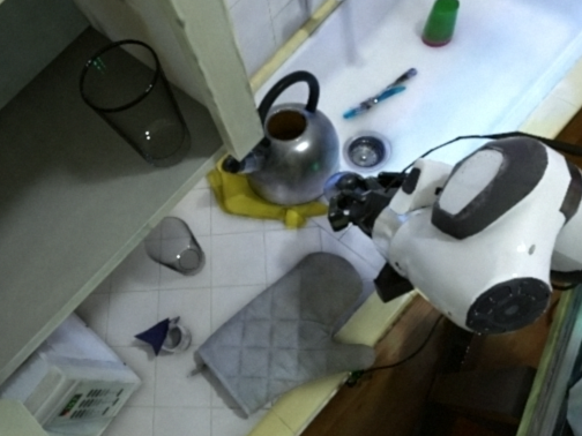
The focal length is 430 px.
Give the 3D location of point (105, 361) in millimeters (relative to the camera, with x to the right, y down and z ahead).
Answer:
(-326, 248, 679)

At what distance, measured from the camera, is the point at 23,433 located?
38.7 centimetres

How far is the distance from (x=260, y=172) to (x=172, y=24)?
0.459 m

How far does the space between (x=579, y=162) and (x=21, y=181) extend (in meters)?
1.935

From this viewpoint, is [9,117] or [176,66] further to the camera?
[9,117]

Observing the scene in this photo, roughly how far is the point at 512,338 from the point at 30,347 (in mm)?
1581

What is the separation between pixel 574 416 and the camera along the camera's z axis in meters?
0.644

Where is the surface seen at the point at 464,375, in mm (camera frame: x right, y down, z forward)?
(407, 394, 1136)

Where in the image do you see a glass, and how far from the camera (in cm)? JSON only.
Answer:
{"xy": [119, 83], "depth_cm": 43.8}

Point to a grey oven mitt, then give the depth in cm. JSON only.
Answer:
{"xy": [288, 345], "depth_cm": 72.3}

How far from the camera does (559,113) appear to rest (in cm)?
88.5

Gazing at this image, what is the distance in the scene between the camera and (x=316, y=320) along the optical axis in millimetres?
742

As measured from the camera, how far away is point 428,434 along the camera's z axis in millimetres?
1401

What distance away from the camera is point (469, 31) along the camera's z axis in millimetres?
1194

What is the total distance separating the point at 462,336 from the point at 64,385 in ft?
4.267

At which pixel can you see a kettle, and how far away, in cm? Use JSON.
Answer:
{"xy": [307, 150], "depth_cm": 75.8}

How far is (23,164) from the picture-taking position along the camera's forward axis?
521mm

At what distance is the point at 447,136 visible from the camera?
1093 mm
